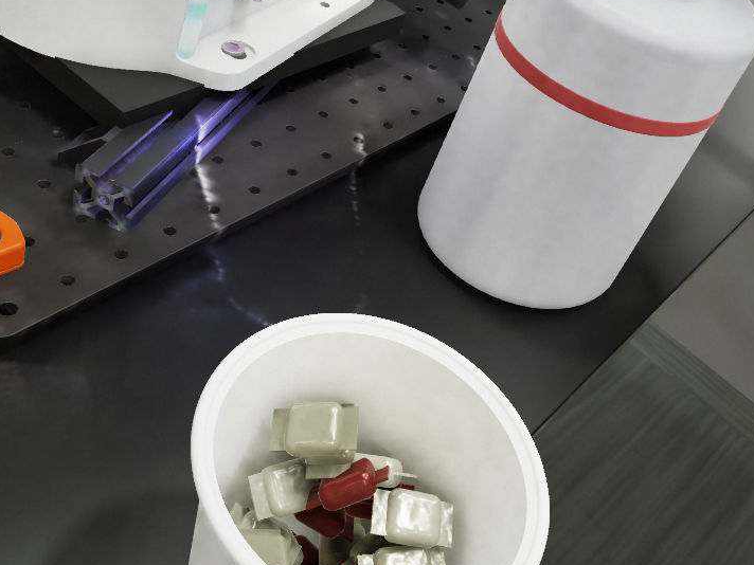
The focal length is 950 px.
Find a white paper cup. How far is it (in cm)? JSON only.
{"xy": [402, 532], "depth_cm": 25.4}
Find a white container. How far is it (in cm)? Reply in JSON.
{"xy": [586, 162], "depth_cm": 40.5}
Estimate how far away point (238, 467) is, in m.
0.273
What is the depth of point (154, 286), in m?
0.397
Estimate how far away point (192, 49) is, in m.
0.434
